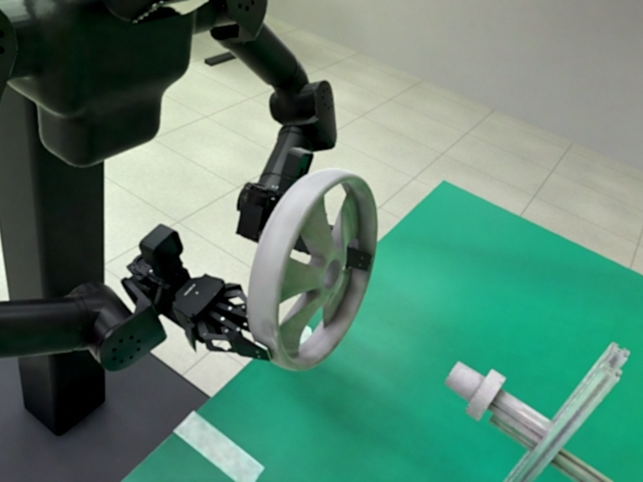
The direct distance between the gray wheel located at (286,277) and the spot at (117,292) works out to 164.4 cm.
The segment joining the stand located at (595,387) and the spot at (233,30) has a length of 79.6 cm.
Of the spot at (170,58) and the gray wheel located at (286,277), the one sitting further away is the spot at (170,58).
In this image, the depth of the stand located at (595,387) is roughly 67.2 cm.
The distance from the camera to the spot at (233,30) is 103.6 cm.
